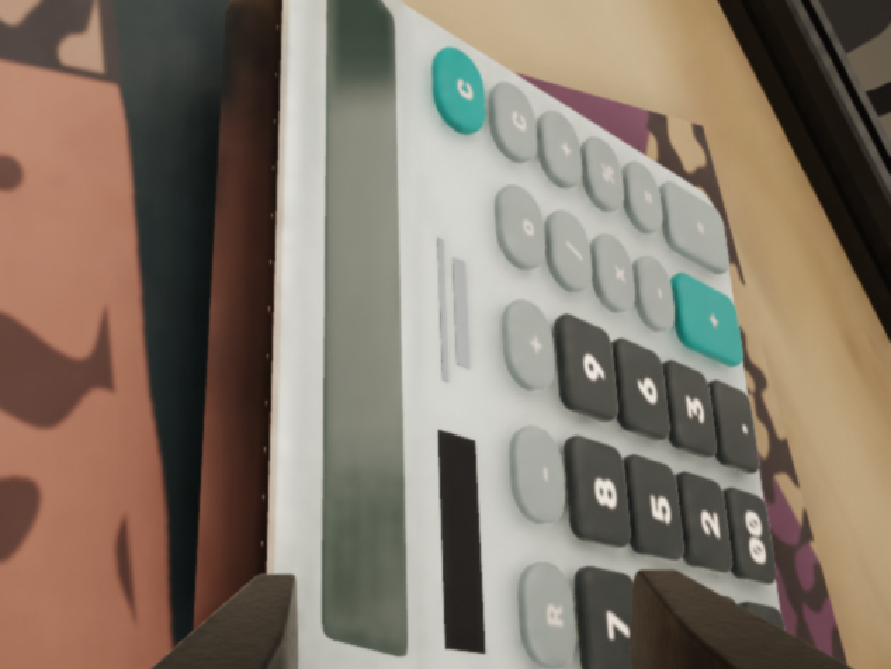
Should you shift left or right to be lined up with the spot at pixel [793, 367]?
right
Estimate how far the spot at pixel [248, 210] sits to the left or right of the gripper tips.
left 26 mm
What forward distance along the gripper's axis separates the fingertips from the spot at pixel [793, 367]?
about 197 mm
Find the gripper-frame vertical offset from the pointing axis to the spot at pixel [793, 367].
down 35 mm
